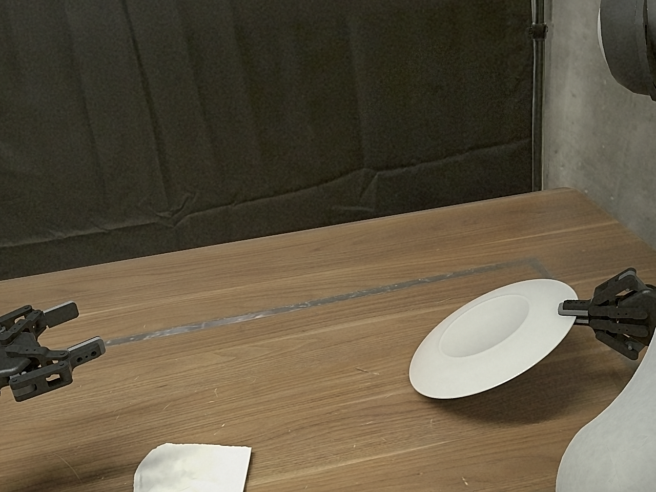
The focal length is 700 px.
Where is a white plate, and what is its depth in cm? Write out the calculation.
Location: (476, 333)
Edge pixels: (410, 380), (577, 297)
Apparent size = √((577 − 410)² + (380 − 297)²) = 186 px
Actual size ≈ 25.7 cm
Distance from the camera = focal length × actual size / apparent size = 700 × 25.7 / 186 = 96.7 cm
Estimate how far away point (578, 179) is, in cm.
150.8
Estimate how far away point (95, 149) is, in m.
1.265
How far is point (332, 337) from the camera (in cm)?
112.2
